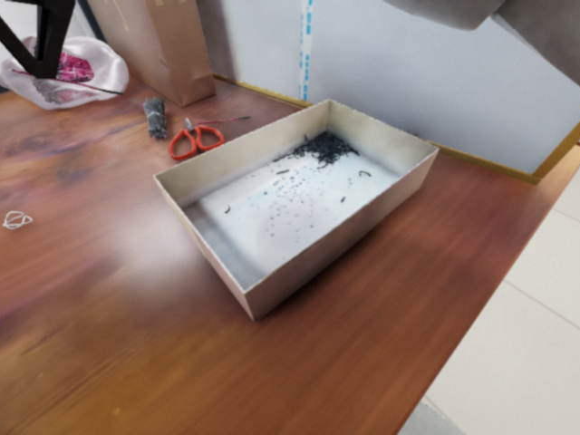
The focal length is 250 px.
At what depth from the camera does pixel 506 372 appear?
815 millimetres

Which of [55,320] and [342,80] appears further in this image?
[342,80]

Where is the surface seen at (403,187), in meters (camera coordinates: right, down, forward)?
(0.115, -0.031, 0.254)

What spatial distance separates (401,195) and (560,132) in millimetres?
175

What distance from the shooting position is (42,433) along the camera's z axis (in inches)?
6.28

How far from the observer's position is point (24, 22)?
0.492 metres

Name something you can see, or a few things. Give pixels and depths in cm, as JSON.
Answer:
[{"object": "cardboard box tray", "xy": [262, 226], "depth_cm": 26.4}, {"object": "red handled scissors", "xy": [191, 138], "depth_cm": 36.7}]

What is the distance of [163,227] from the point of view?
270mm

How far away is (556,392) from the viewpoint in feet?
2.554

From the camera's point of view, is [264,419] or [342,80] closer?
[264,419]

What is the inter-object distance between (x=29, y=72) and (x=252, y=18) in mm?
308

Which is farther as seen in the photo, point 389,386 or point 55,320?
point 55,320

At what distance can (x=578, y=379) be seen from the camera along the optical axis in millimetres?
801

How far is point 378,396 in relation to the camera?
0.169 meters

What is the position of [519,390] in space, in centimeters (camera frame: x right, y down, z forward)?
(71.6, 53.8, 78.5)

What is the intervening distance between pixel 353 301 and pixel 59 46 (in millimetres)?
341

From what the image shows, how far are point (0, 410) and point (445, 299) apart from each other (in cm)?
33.4

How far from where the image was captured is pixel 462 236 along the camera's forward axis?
0.255m
